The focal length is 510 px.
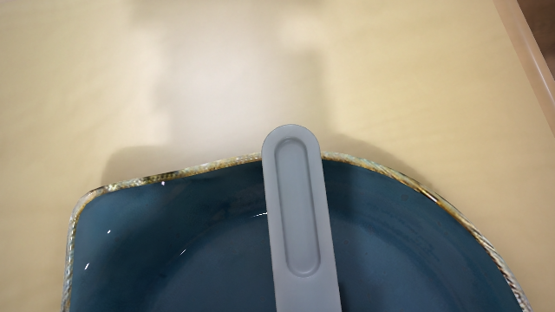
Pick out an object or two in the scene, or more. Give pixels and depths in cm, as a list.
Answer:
- utensil (306,289): 14.8 cm

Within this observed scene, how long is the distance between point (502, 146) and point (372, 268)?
92mm

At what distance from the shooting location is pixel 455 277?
0.21 m

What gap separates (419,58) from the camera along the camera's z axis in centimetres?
26.8

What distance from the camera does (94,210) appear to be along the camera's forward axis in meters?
0.20

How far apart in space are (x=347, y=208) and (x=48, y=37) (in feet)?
0.61

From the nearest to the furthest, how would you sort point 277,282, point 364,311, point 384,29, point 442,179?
1. point 277,282
2. point 364,311
3. point 442,179
4. point 384,29

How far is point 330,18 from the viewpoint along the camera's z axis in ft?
0.91

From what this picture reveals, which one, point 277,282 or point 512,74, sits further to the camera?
point 512,74

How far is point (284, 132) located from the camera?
0.16 m

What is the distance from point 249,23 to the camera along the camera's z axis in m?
0.28

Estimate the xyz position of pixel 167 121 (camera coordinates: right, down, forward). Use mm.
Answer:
(-56, -17, 260)

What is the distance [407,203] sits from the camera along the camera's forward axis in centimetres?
21.5

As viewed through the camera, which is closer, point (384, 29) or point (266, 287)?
point (266, 287)

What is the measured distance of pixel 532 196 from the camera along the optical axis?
9.52 inches

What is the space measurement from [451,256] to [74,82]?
8.06 inches

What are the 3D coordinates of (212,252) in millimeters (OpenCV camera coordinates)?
(-28, 43, 225)

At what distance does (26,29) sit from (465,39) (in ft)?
0.78
